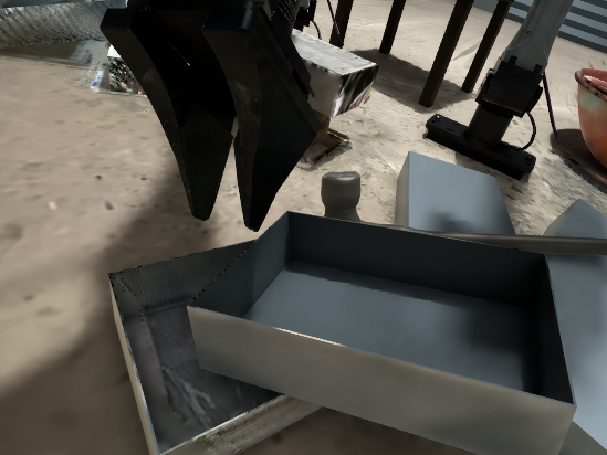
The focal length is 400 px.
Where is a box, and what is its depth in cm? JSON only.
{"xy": [397, 331], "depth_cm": 27.6}
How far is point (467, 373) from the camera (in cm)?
24.5
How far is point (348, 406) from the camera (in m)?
0.218
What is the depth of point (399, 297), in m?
0.309
